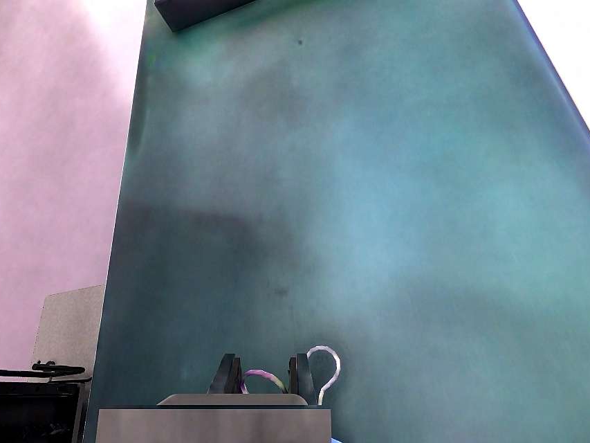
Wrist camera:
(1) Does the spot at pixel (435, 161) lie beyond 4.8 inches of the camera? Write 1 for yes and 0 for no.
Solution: 1
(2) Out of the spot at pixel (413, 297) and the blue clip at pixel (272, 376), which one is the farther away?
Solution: spot at pixel (413, 297)
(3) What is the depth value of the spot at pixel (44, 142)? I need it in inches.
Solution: 63.7
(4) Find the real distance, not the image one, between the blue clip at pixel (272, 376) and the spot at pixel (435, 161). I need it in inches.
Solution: 5.8
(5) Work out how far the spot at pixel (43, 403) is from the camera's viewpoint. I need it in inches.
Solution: 24.4
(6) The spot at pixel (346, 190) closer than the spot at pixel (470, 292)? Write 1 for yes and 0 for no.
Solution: 0
